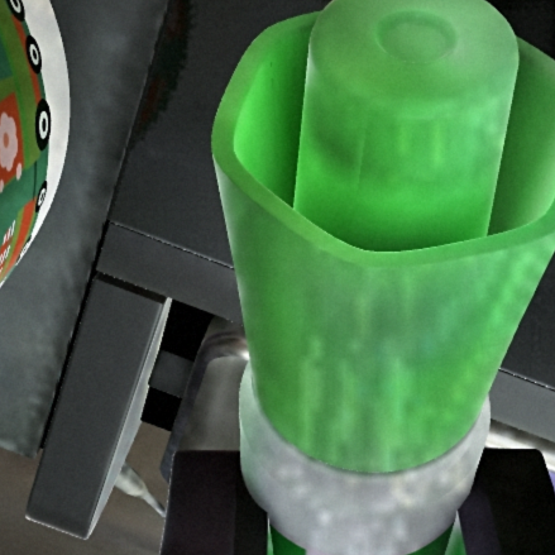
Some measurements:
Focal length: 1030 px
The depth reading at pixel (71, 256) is 26.3cm.
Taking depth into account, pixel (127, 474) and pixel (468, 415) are 90.8cm apart.
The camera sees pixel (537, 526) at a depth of 7.2cm.
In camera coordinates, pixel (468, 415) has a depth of 6.2cm.
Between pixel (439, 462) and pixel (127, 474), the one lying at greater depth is pixel (127, 474).
